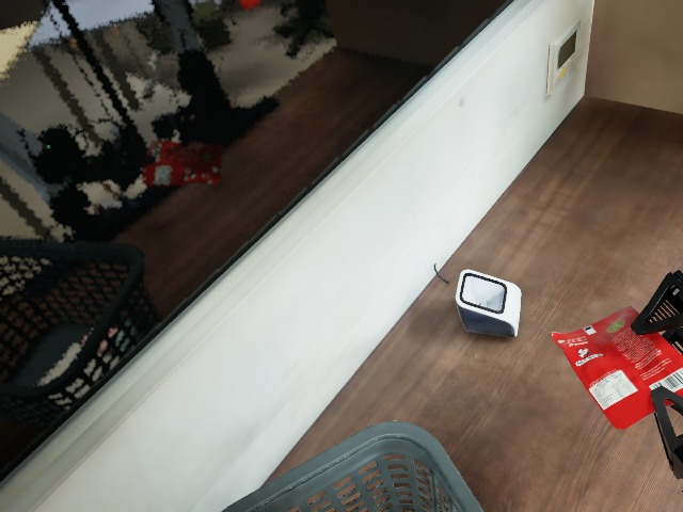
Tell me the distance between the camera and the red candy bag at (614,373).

25.1 inches.

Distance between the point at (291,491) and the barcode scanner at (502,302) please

21.0 inches.

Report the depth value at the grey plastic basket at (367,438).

25.1 inches.

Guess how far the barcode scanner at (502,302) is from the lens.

38.8 inches.

